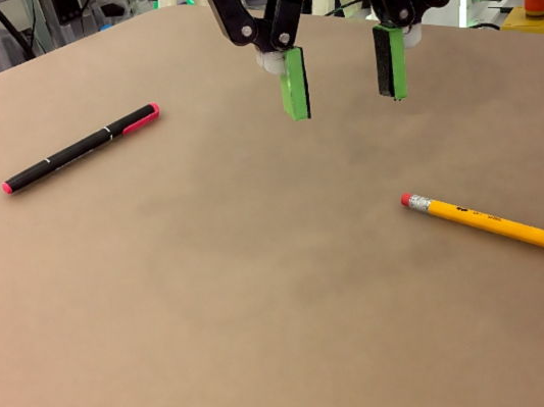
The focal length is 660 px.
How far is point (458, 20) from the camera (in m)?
0.846
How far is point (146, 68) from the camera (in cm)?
62.7
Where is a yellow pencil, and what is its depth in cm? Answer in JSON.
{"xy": [532, 238], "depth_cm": 30.4}
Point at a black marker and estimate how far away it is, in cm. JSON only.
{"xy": [98, 137], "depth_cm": 48.4}
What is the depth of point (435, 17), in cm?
84.2
